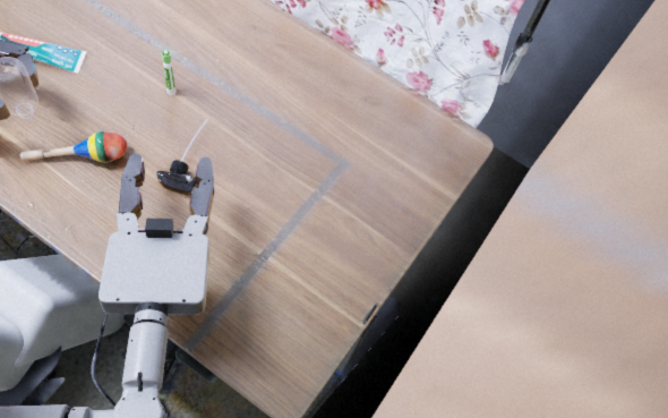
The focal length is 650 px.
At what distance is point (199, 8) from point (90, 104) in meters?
0.35

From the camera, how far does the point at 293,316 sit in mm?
1165

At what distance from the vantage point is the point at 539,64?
209.8 centimetres

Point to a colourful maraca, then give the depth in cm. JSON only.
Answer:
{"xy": [105, 144], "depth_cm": 122.0}

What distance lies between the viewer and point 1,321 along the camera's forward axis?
1499 millimetres

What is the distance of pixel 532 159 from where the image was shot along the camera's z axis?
2428mm

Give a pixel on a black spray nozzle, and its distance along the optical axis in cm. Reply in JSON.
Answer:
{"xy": [182, 186], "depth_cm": 123.6}

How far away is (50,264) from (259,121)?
76.0 centimetres

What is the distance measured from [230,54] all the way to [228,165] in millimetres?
288

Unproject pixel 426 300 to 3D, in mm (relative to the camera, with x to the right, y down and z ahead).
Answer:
(308, 307, 2160)

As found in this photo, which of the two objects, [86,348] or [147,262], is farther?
[86,348]

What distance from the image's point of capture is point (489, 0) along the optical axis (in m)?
1.17

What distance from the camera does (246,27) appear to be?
147.6 centimetres

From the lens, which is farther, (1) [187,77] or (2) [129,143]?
(1) [187,77]

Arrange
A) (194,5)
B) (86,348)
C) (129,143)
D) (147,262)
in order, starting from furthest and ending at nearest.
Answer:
(86,348) > (194,5) > (129,143) > (147,262)

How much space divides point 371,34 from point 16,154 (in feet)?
2.51

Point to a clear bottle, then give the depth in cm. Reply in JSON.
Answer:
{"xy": [2, 71], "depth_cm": 111.3}

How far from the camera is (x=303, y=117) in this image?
1.38 metres

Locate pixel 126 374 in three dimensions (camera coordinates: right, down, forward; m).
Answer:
(-0.288, 0.229, 0.901)

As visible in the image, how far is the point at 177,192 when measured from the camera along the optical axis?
1242 mm
